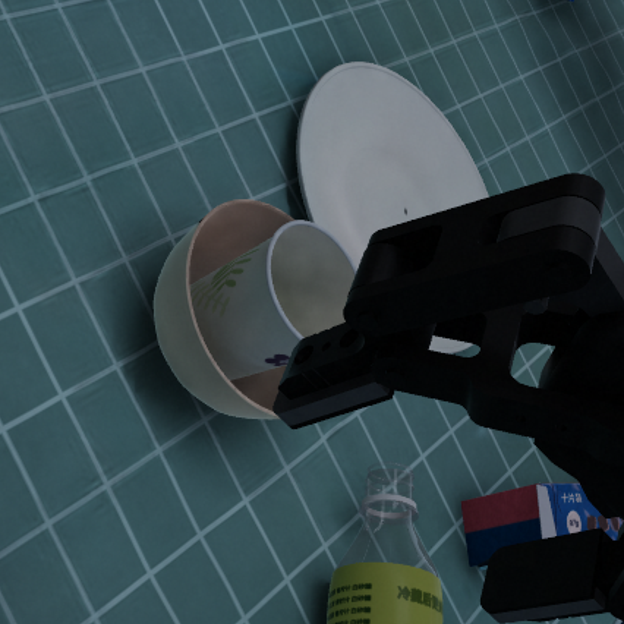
Quick sanity check: point <550, 98> more than 3000 mm out from the camera? -> No.
What's the depth of point <614, 447> in this frame? (in millimetres) -> Its depth is about 275 mm.
Depth of point <6, 252> from the viewer? (in millimetres) -> I'd estimate 578 mm.
How far off is point <249, 195> from whoever took this picture? (in millimetres) -> Depth: 721 mm.
Which is nearest the camera out of point <591, 110> and point <132, 233>? -> Point <132, 233> is closer.
Give me the range from the camera to point <299, 299>. (in millimetres) -> That's 647 mm.
I'd like to know the distance between point <550, 98> and point <132, 233>. (in millimetres) -> ~520 mm
How distant is point <6, 252> from point <249, 195>? (in millimetres) -> Close to 185 mm.
